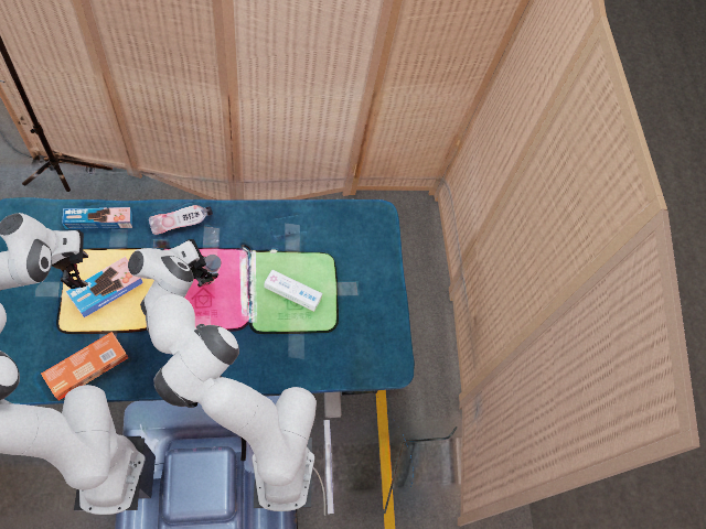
**Question:** What is the true 3D distance from the long white box at pixel (311, 298) to the green mat at pixel (319, 269)? (in centimetres)
**Answer:** That's roughly 14cm.

**Question:** The long white box at pixel (311, 298) is how far from the camera? (in centimetres)
**Answer:** The long white box at pixel (311, 298) sits about 229cm away.

**Question:** Say the depth of the clear drink bottle at pixel (170, 218). (in centimetres)
**Answer:** Looks like 233cm.

**Question:** For this photo, is the spot at (231, 172) or the green mat at pixel (319, 269) closer to the camera?
**Answer:** The green mat at pixel (319, 269) is closer.

**Question:** Which one is closer to the lens, the spot at (438, 86) or the orange box at pixel (70, 377), in this image?
**Answer:** That would be the orange box at pixel (70, 377).

**Question:** Estimate how far from the lens the spot at (188, 305) is. (in centimetres)
**Answer:** I'd say 171cm.

